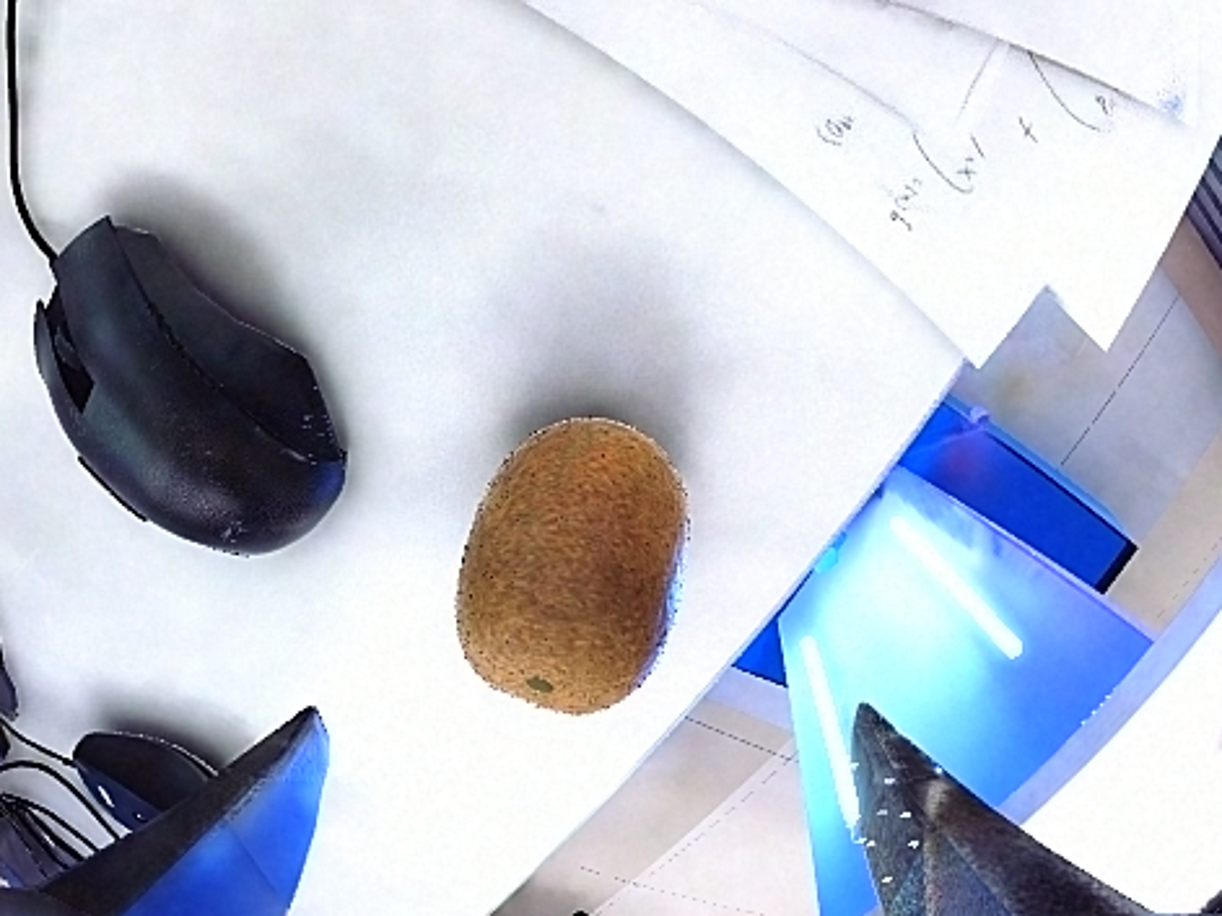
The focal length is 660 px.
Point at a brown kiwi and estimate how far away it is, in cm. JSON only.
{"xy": [566, 507], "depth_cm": 12.8}
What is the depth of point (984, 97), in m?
0.13
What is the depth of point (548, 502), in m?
0.13
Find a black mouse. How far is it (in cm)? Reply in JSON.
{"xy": [143, 341], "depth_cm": 12.6}
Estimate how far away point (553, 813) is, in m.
0.25
